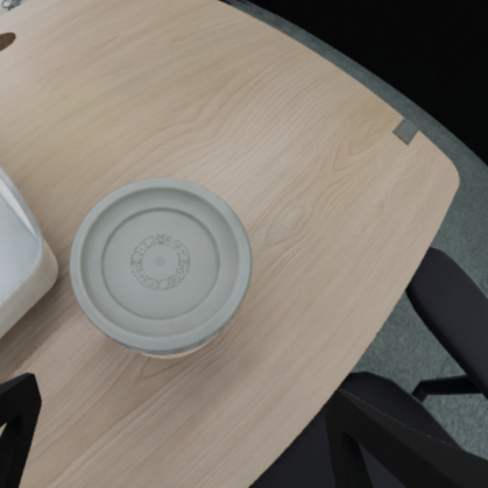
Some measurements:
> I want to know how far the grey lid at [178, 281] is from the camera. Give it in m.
0.147 metres
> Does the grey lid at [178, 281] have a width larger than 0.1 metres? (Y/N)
N
